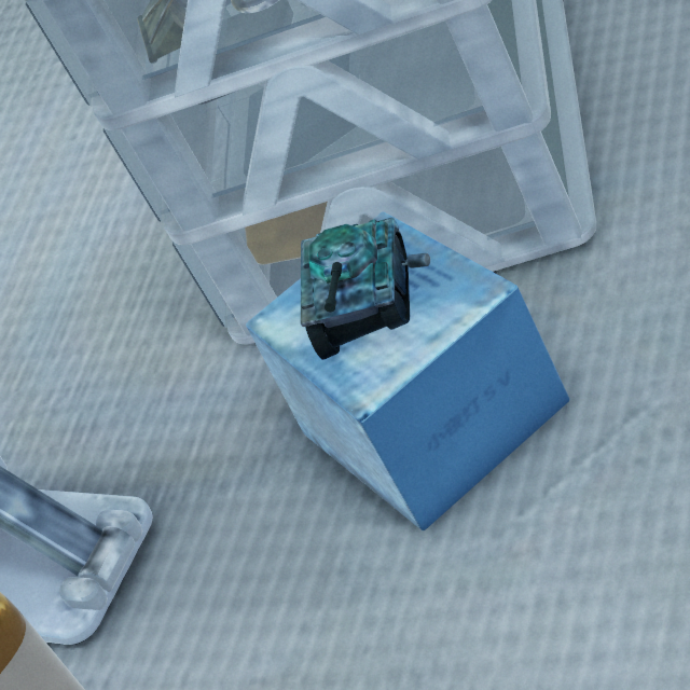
Input: Depth comparison between point (x=83, y=548) and point (x=4, y=22): which is farther? Return JSON.
Output: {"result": "point (x=4, y=22)"}
Input: Estimate the distance from the camera to point (x=506, y=567). Report lengths in mm. Return JSON.
Output: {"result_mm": 679}
Input: Range to point (x=216, y=617) in mm? Return JSON.
Output: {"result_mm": 715}
